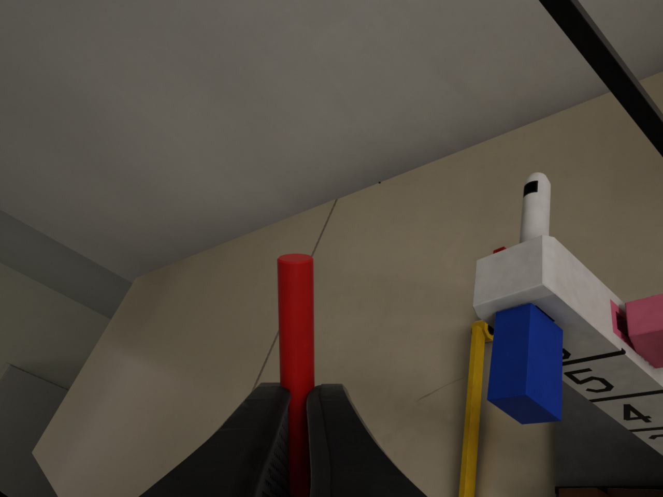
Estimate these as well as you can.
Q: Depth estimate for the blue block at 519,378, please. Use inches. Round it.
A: 5
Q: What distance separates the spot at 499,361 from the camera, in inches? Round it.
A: 6
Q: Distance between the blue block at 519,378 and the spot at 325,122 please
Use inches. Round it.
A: 27
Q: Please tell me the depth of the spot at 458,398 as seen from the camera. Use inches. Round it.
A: 19
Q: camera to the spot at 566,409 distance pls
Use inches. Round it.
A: 15
